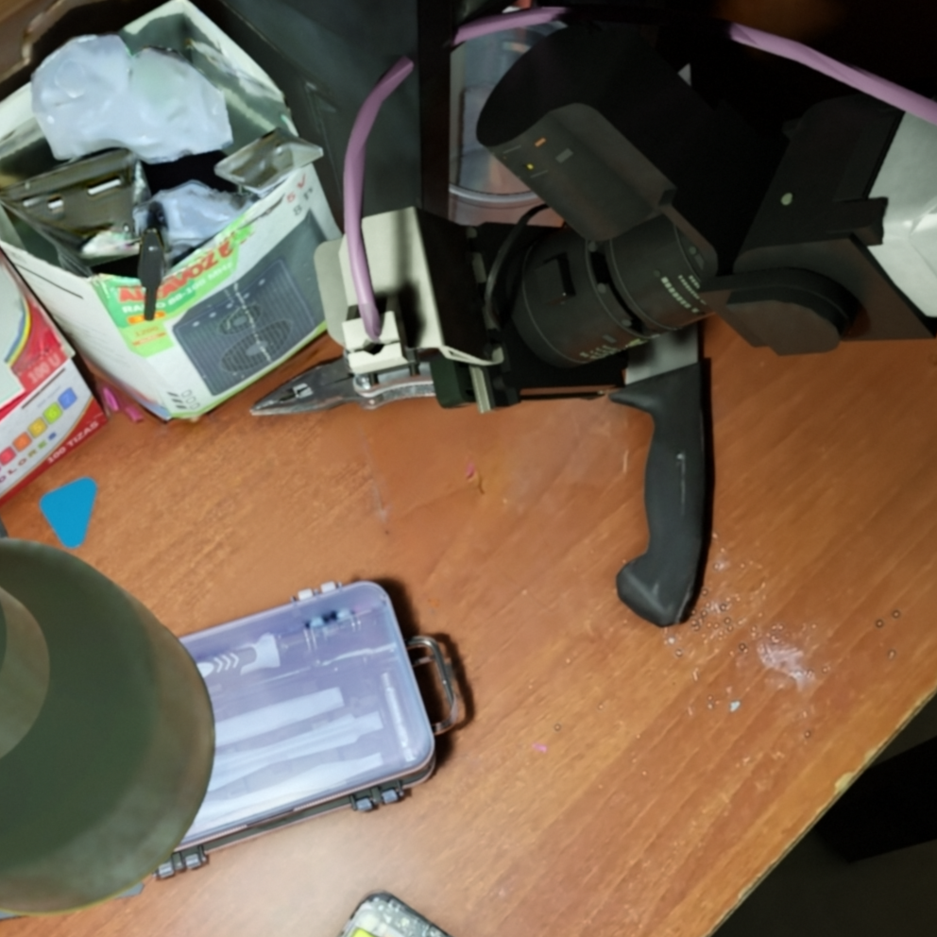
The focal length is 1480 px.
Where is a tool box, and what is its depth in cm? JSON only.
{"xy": [345, 705], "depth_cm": 66.1}
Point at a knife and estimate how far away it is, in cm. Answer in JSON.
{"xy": [679, 417], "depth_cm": 74.7}
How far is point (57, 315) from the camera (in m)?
0.68
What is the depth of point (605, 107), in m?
0.51
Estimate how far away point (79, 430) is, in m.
0.74
